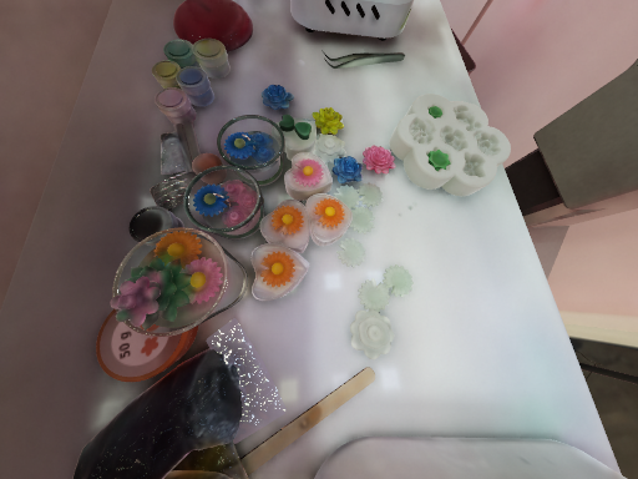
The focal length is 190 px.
- What depth does the camera see the wooden stir stick at (277, 442) at? In cm, please.
- 13.4 centimetres
- What depth does the camera see the glass candle cup at (173, 292) at? In cm, please.
- 9.4 centimetres
- What depth does the camera see the heart candle at (282, 265) at? In cm, please.
- 14.8 centimetres
- What depth does the camera see the white silicone succulent mold at (476, 157) at? In cm, please.
- 19.7 centimetres
- What depth does the camera see point (368, 26) at? In cm, please.
- 23.6 centimetres
- What depth does the camera see point (176, 286) at? In cm, please.
- 9.8 centimetres
- Which is the far one, point (310, 56) or point (239, 309)?
- point (310, 56)
- is the camera less than 30 centimetres away from point (329, 368)
- yep
